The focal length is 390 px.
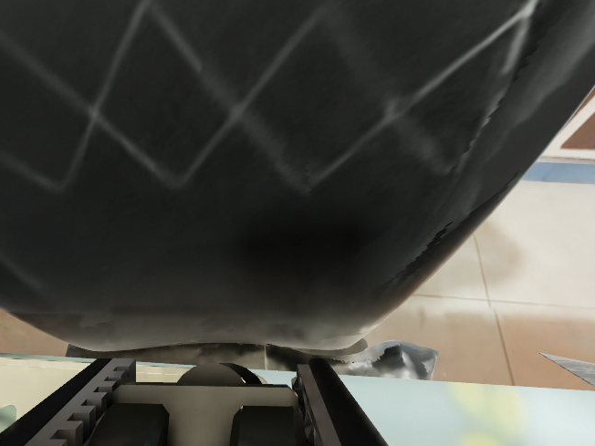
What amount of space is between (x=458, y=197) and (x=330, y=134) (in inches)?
3.06

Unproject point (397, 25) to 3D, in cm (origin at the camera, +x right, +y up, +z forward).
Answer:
(4.0, 8.2, 17.1)

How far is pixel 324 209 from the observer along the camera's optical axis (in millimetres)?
241

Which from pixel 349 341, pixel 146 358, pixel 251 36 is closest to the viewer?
pixel 251 36

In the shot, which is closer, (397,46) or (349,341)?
(397,46)

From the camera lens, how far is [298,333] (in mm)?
402

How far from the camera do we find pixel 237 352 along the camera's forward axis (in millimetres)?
467

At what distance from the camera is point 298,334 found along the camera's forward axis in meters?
0.405

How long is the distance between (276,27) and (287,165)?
0.072 meters

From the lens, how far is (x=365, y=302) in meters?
0.317

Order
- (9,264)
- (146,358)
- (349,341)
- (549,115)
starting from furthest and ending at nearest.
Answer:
(146,358) > (349,341) > (9,264) > (549,115)

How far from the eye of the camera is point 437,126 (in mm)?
197

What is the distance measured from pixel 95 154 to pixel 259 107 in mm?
95

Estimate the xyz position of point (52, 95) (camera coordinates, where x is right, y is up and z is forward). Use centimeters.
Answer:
(-11.8, 6.1, 17.7)

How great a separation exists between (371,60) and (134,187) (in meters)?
0.148

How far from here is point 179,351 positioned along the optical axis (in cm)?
46.0

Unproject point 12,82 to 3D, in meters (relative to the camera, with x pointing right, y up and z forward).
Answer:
(-0.133, 0.065, 0.169)

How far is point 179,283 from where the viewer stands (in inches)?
12.50

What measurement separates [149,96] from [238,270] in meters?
0.156

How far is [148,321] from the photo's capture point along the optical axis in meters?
0.367

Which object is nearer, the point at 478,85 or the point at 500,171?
the point at 478,85

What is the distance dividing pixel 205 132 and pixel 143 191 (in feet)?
0.198

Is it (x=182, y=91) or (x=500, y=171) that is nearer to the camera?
(x=182, y=91)
